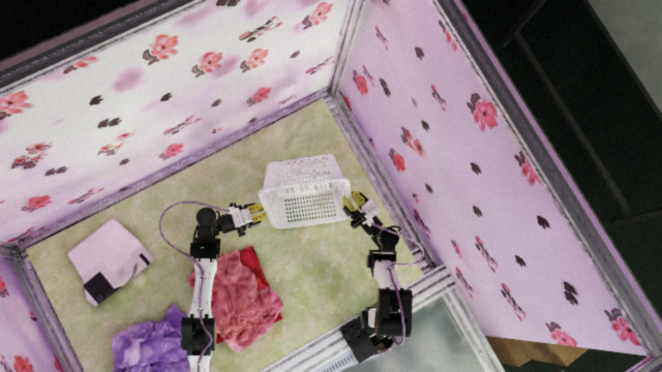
[INFO] depth to the white plastic bin at column 294, row 189: 2.01 m
[INFO] depth order the spot at pixel column 145, row 247 vs the spot at pixel column 627, row 59 - farther: the spot at pixel column 627, row 59
[INFO] sensor-to-spot at pixel column 122, row 321 distance: 1.95 m
[INFO] distance from camera to the spot at pixel column 58, row 220: 1.99 m
[INFO] straight-line distance the spot at pixel column 145, row 247 to the white plastic bin at column 294, row 189: 0.52 m
[INFO] depth reading for the spot at pixel column 197, row 240: 1.81 m
[INFO] Euclidean the spot at pixel column 122, row 321–the spot at pixel column 58, row 220: 0.39 m
